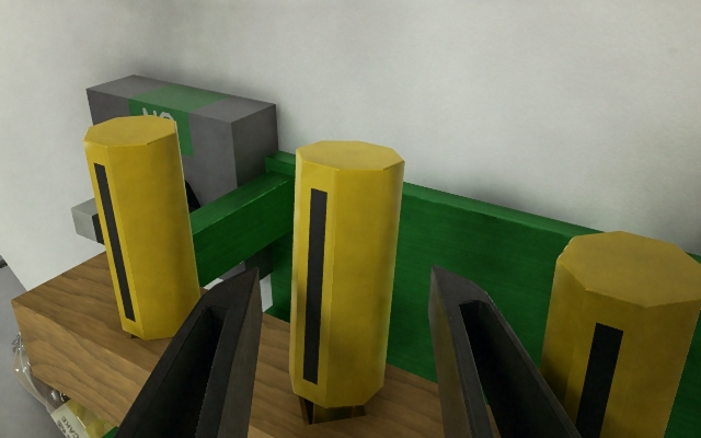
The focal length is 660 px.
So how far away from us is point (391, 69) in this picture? 0.184 m or so.
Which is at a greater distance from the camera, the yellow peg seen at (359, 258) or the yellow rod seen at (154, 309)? Probably the yellow rod.
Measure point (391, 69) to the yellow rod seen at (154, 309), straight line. Around 0.095 m.
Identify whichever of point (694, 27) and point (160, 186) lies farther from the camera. Point (694, 27).
